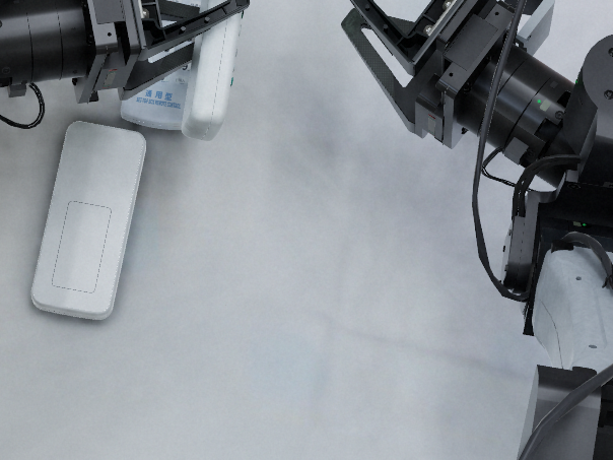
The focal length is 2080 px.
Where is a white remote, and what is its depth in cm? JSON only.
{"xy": [218, 68], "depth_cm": 124.5}
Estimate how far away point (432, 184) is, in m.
1.417
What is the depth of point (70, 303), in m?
1.373
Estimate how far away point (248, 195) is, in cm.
141.4
